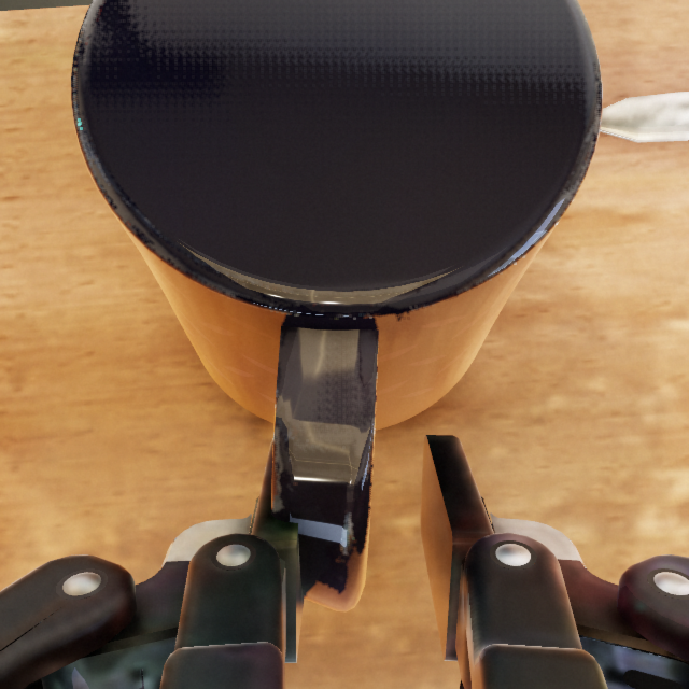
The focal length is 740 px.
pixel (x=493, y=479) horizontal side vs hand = right
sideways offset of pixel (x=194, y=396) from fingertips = left by 45 millimeters
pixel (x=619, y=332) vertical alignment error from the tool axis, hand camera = up by 9 millimeters
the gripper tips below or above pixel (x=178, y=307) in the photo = below
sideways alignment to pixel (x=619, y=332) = right by 72 millimeters
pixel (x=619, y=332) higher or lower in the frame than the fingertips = higher
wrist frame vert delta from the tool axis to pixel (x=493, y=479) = down by 25 millimeters
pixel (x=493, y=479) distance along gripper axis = 46 millimeters
